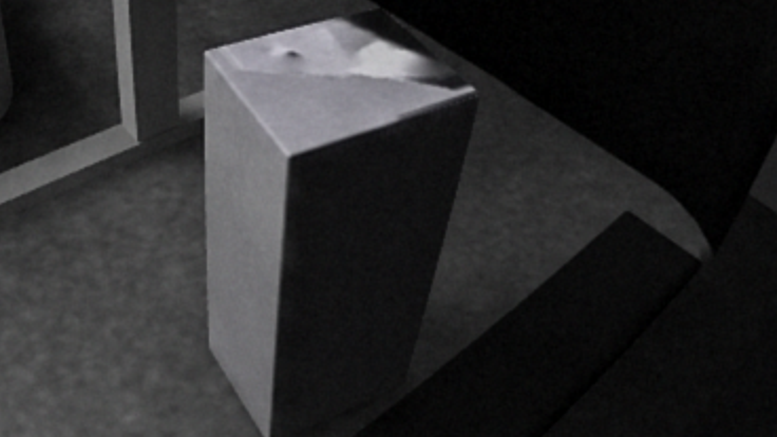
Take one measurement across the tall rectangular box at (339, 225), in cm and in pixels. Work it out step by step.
Real size: about 25.4 cm
Edge pixels: (207, 225), (447, 225)
Size in the image = 447 - 207 = 240 px
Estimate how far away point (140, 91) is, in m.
1.272
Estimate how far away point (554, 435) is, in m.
0.997
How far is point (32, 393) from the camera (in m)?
0.982
